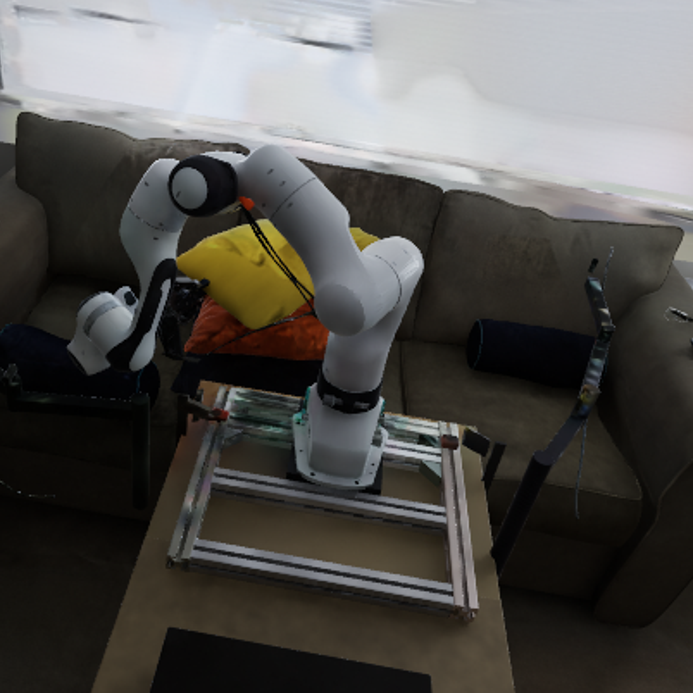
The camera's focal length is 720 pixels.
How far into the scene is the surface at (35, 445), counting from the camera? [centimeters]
180 cm
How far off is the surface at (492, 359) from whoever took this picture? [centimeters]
210 cm
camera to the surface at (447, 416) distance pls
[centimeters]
198 cm
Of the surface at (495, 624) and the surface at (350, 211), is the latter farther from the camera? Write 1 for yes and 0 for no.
1
